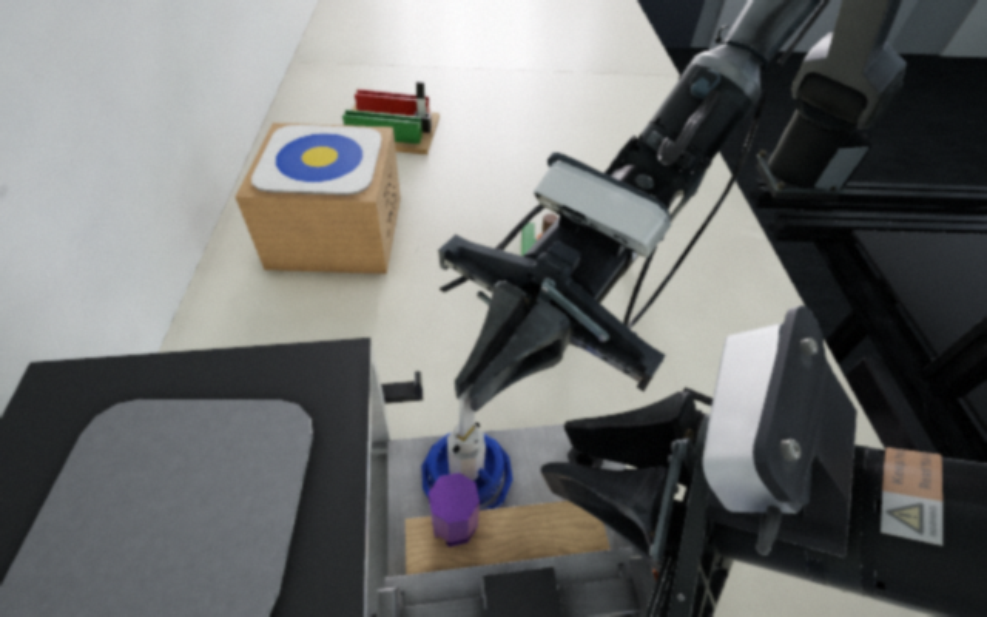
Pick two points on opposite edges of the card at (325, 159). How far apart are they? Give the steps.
Physical span ≈ 12.3 cm
Edges: (261, 157), (376, 162)
Span in pixels = √((376 - 261)² + (162 - 157)²) = 115 px
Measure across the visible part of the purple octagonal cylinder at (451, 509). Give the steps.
Physical span ≈ 2.7 cm
Edges: (430, 513), (479, 506)
Span in pixels = √((479 - 430)² + (513 - 506)²) = 49 px
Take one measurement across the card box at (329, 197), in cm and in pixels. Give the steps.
Physical span ≈ 19.3 cm
Edges: (236, 194), (400, 201)
Span in pixels = √((400 - 236)² + (201 - 194)²) = 164 px
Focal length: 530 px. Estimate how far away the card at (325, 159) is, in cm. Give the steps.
Depth = focal length · physical span / span in pixels = 530 · 12.3 / 115 = 56.7 cm
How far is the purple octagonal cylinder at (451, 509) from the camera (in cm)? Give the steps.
Depth = focal length · physical span / span in pixels = 530 · 2.7 / 49 = 29.2 cm
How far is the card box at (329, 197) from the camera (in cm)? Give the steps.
Depth = focal length · physical span / span in pixels = 530 · 19.3 / 164 = 62.4 cm
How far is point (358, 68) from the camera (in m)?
0.94
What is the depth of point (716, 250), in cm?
66.6
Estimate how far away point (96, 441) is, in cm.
28.2
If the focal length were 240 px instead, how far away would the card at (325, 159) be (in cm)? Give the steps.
Depth = focal length · physical span / span in pixels = 240 · 12.3 / 115 = 25.7 cm
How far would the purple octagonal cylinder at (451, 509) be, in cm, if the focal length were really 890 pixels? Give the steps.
Depth = focal length · physical span / span in pixels = 890 · 2.7 / 49 = 49.0 cm
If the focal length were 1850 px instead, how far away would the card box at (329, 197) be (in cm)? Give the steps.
Depth = focal length · physical span / span in pixels = 1850 · 19.3 / 164 = 217.7 cm
